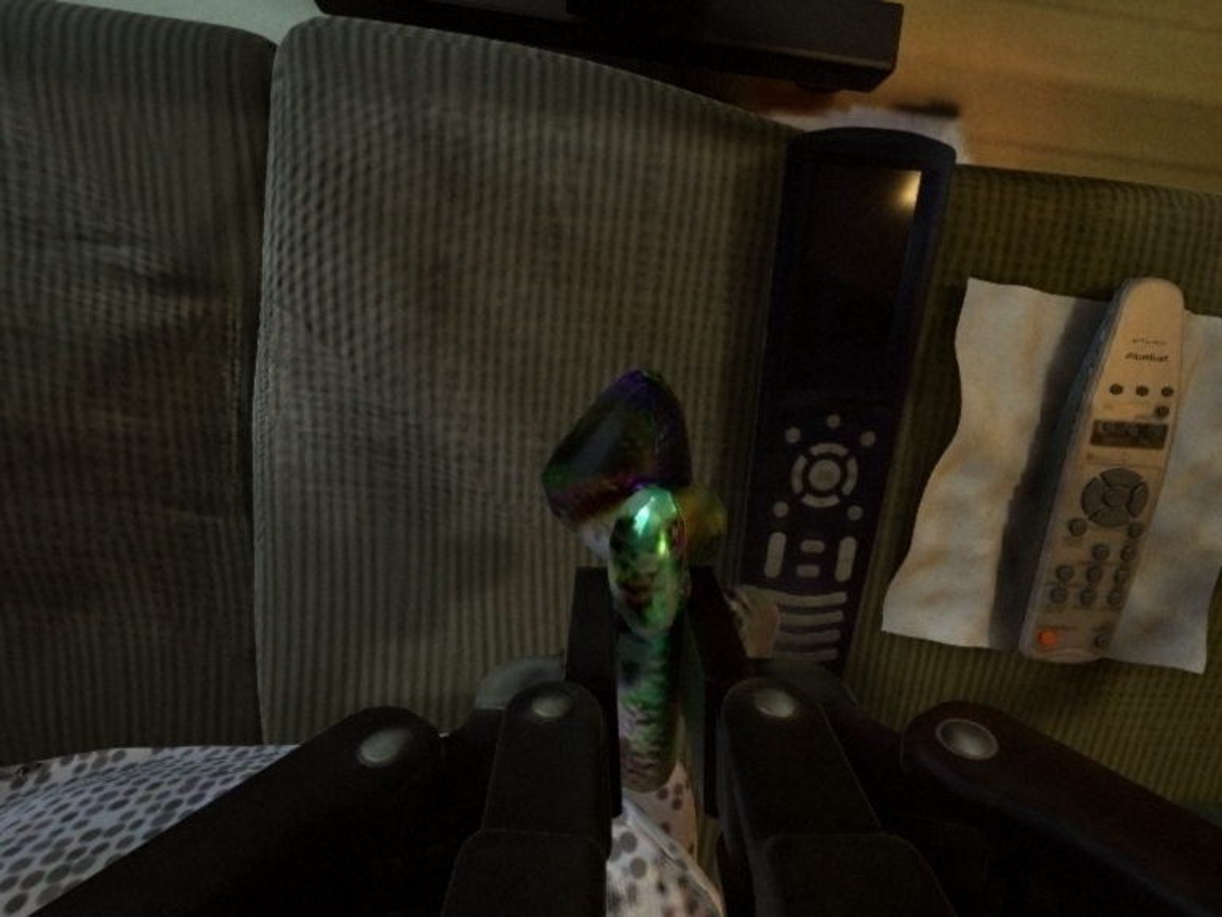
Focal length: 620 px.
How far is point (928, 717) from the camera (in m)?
0.07
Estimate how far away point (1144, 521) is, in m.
0.27
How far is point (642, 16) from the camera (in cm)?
58.4
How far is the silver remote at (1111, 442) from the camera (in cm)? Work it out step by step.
Actual size: about 16.9 cm
Edge pixels: (1049, 662), (1159, 278)
Size in pixels = sqrt((1159 - 1049)^2 + (662 - 278)^2) = 399 px
Distance = focal length * actual size / size in pixels = 620 * 16.9 / 399 = 26.3 cm
